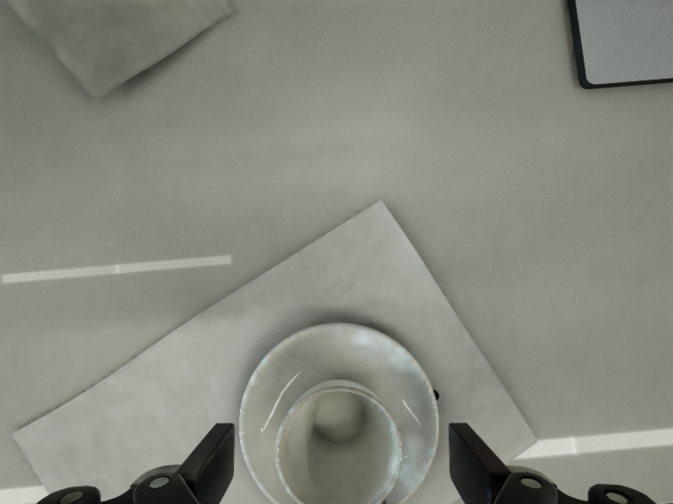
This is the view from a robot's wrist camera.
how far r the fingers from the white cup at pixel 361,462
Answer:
6.1 centimetres
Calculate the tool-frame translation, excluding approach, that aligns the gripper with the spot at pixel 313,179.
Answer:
left by 1.8 centimetres, up by 13.5 centimetres
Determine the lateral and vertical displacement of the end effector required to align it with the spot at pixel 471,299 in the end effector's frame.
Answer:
right by 8.9 centimetres, up by 5.3 centimetres
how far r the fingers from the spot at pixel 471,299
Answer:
12.8 centimetres
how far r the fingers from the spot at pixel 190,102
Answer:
22.9 centimetres
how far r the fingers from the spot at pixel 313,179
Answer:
15.6 centimetres
